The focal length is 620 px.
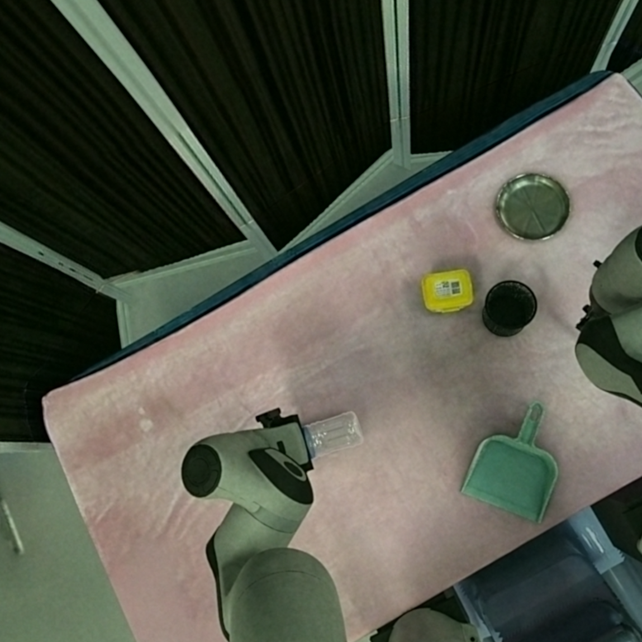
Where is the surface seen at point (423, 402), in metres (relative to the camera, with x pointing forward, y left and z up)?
(1.186, -0.197, -0.156)

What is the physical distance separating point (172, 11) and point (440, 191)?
0.604m

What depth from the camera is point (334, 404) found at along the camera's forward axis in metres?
1.212

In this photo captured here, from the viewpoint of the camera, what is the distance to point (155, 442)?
1.255 m

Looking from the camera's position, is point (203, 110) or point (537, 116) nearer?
point (203, 110)

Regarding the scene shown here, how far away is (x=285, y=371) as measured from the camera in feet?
4.065

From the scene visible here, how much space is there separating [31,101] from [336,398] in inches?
29.81

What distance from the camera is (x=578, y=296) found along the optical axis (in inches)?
46.28

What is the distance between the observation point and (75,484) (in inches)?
49.84

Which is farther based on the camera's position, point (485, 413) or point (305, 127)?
point (305, 127)

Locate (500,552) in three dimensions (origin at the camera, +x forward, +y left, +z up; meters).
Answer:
(1.118, -0.322, -0.416)

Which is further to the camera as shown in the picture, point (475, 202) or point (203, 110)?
point (475, 202)

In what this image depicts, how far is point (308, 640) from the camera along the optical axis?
0.519 meters

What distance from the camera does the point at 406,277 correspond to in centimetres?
123.5

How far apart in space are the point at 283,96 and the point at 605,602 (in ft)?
3.938

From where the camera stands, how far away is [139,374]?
1.281 m

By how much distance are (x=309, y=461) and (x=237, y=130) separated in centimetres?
71.2
